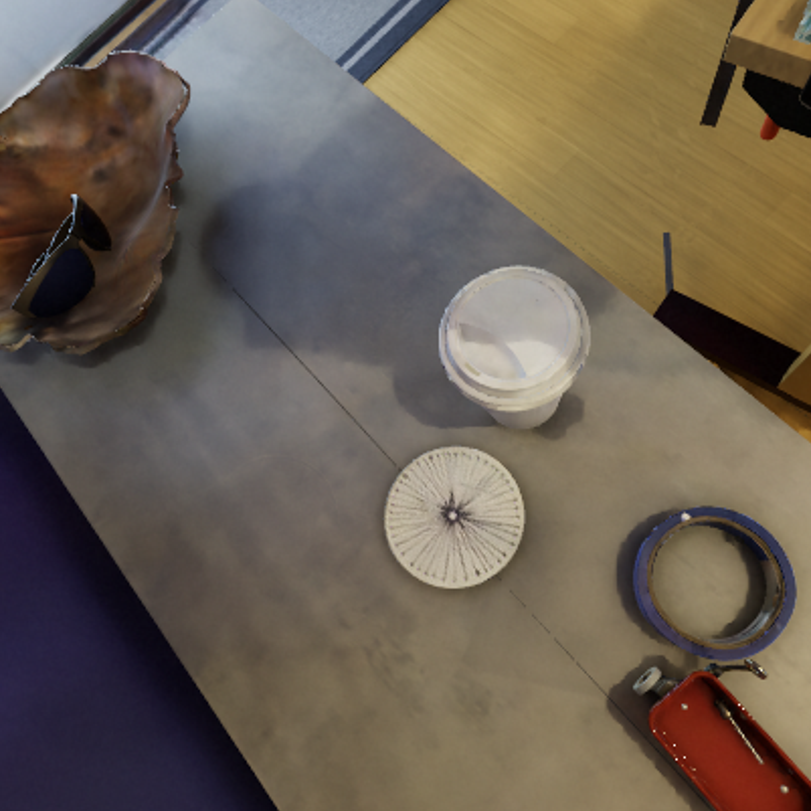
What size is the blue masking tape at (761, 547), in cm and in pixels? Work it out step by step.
Real size ≈ 9.6 cm
Edges: (662, 636), (768, 531)
Size in pixels = √((768 - 662)² + (636 - 531)²) = 149 px
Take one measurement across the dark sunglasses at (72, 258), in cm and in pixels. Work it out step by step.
Real size ≈ 10.6 cm
Edges: (41, 317), (96, 214)
Size in pixels = √((96 - 41)² + (317 - 214)²) = 117 px
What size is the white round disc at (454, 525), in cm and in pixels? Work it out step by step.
Real size ≈ 10.3 cm
Edges: (454, 446), (454, 588)
Size in pixels = 588 - 446 = 142 px
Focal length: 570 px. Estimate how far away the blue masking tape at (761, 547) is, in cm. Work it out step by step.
Distance = focal length × real size / size in pixels = 570 × 9.6 / 149 = 36.7 cm
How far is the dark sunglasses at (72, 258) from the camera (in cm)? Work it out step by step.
Distance = focal length × real size / size in pixels = 570 × 10.6 / 117 = 51.6 cm
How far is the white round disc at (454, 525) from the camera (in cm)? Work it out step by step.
Distance = focal length × real size / size in pixels = 570 × 10.3 / 142 = 41.3 cm
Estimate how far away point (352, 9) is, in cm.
158.9
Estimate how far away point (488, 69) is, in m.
1.465
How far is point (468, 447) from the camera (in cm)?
43.1
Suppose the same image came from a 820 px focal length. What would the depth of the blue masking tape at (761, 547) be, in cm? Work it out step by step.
Distance = focal length × real size / size in pixels = 820 × 9.6 / 149 = 52.8 cm
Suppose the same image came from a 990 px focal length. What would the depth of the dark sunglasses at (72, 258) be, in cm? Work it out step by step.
Distance = focal length × real size / size in pixels = 990 × 10.6 / 117 = 89.7 cm
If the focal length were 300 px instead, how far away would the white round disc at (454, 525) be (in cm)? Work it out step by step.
Distance = focal length × real size / size in pixels = 300 × 10.3 / 142 = 21.8 cm
